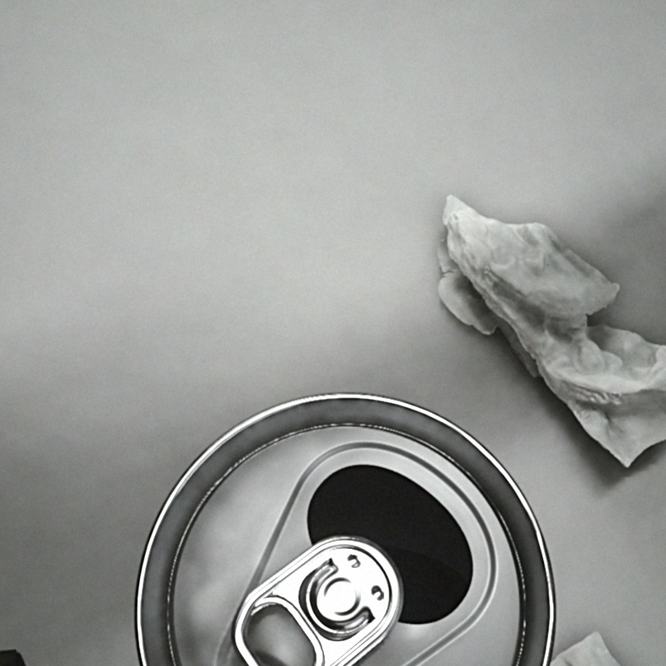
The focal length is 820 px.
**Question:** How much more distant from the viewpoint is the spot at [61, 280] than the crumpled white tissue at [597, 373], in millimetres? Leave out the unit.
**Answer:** 51

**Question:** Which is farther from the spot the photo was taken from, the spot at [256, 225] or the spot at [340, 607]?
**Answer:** spot at [256, 225]

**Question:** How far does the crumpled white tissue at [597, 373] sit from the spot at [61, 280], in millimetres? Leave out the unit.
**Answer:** 182

